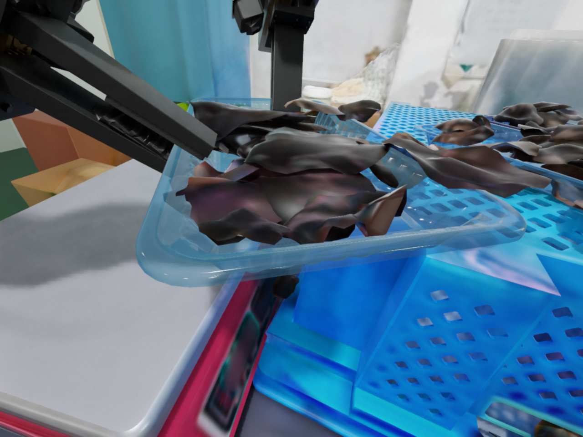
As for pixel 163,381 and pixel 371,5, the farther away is pixel 371,5.
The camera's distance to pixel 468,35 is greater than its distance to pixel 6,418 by 587 millimeters.
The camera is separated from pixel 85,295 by 167 millimeters.
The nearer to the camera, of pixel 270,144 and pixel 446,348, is pixel 270,144.
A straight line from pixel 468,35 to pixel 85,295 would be 1010 millimeters long.
